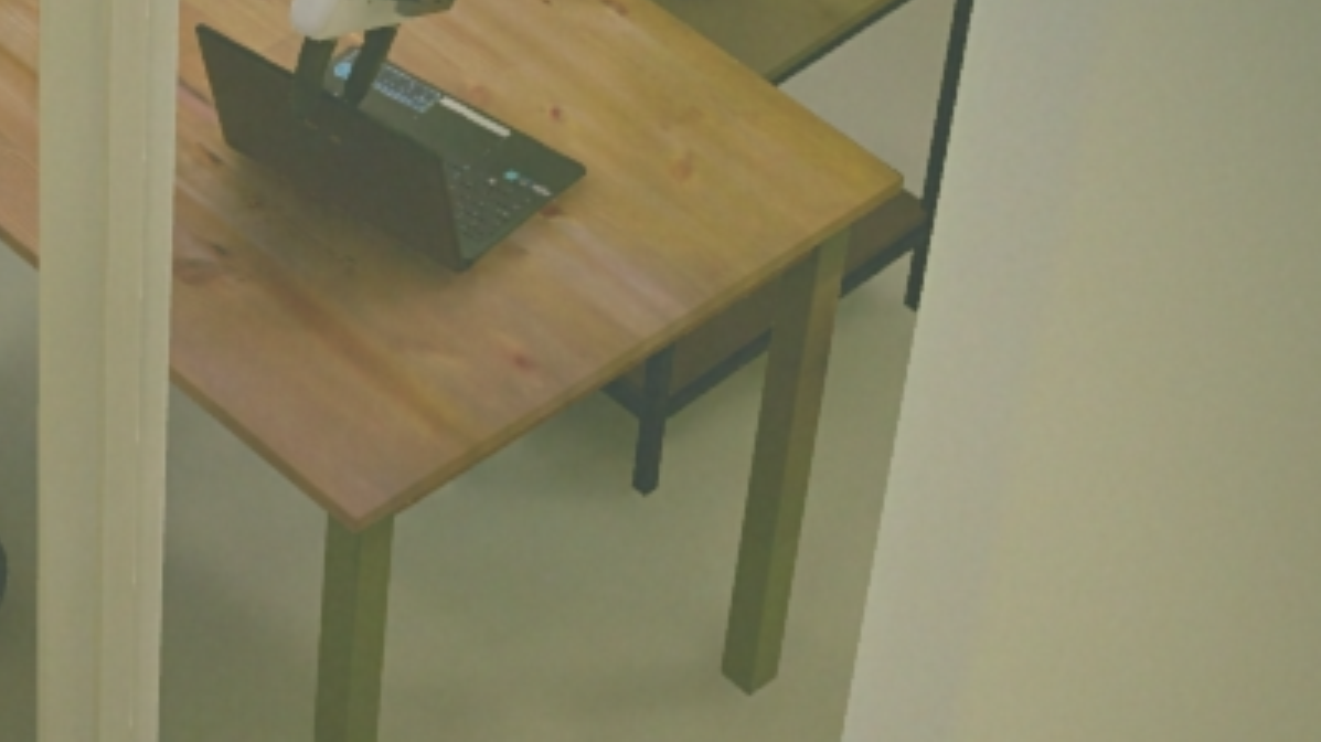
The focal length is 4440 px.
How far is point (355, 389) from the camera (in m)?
4.156
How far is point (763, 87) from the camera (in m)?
4.503
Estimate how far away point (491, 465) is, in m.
5.126
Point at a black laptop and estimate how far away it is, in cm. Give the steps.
Position in the image: (402, 180)
Endpoints: (199, 46), (526, 223)
Size in pixels = √((526 - 199)² + (223 - 46)²) = 372 px
Actual size ≈ 36.5 cm
Depth = focal length × actual size / size in pixels = 4440 × 36.5 / 372 = 435.6 cm
